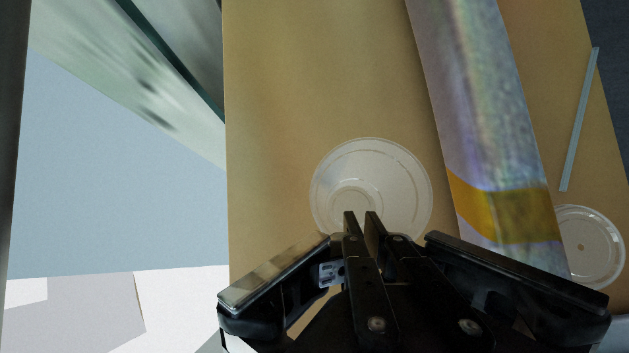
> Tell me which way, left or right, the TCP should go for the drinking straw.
Right
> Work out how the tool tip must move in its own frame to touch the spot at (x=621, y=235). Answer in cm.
Right by 30.8 centimeters, down by 5.5 centimeters, forward by 9.5 centimeters
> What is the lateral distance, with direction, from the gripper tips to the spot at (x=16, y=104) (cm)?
Left by 22.4 centimeters
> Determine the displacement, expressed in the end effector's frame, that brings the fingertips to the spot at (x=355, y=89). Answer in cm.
Right by 1.9 centimeters, up by 10.1 centimeters, forward by 18.3 centimeters
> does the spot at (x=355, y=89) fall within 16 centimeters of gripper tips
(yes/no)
No
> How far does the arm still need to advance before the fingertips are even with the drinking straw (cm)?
15.3 centimeters
